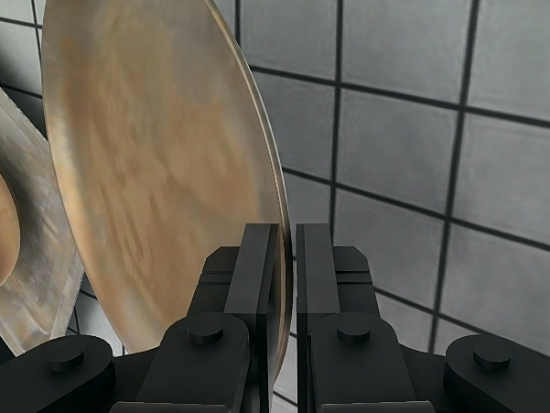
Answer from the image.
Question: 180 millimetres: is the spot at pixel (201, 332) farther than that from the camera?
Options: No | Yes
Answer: No

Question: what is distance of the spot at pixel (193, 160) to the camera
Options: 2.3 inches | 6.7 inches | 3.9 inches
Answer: 6.7 inches

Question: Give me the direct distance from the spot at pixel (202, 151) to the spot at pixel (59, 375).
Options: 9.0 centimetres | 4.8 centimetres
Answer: 9.0 centimetres

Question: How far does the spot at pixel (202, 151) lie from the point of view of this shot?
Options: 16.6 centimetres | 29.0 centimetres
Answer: 16.6 centimetres

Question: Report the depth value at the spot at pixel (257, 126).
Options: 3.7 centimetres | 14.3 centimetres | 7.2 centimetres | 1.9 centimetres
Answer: 14.3 centimetres

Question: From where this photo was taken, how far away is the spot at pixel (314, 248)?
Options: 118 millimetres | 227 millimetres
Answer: 118 millimetres

